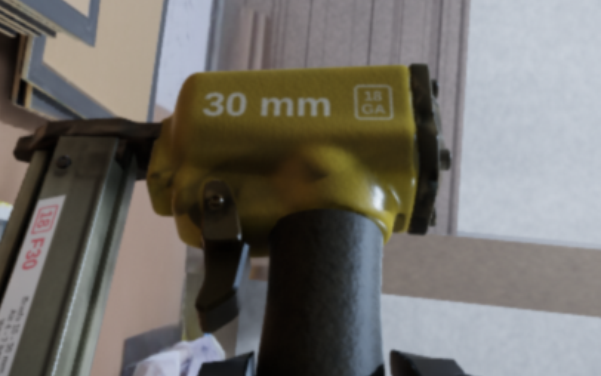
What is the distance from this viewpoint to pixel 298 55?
118.9cm

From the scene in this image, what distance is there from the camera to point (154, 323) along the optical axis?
3.443 ft

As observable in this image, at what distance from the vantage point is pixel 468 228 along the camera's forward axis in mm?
1792

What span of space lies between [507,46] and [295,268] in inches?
68.33

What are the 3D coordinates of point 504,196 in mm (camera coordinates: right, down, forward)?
(522, 20, 1789)

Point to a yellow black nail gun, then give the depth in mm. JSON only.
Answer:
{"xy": [302, 157], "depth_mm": 245}

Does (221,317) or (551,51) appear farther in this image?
(551,51)

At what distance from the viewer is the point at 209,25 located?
119.9 centimetres

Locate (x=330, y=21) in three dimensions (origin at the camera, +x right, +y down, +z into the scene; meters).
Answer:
(0.053, -0.291, 1.187)

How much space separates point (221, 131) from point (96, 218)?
54mm

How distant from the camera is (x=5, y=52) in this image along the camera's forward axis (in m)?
0.579

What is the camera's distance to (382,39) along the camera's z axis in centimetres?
117.4

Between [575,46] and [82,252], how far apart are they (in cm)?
180.0

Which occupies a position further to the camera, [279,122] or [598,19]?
[598,19]

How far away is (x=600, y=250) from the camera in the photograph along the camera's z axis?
1097 mm

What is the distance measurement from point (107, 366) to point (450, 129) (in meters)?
0.650

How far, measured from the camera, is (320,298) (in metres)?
0.213

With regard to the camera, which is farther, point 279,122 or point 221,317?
point 279,122
